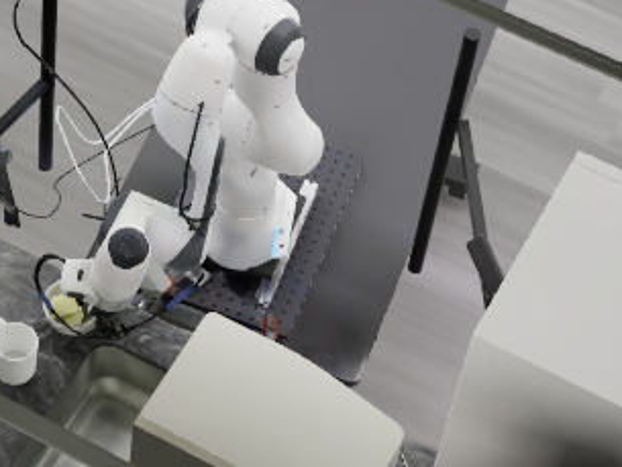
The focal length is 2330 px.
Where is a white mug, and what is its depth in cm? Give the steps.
Position in the image: (15, 353)
Edges: (10, 385), (17, 322)
Size in the image = √((17 - 10)² + (385 - 322)²) = 63 px
Physical size ≈ 11.2 cm
Depth = focal length · physical size / size in the image = 2330 · 11.2 / 63 = 414.2 cm
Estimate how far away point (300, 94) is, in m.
4.707
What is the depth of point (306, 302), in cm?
438.8
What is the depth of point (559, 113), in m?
5.604
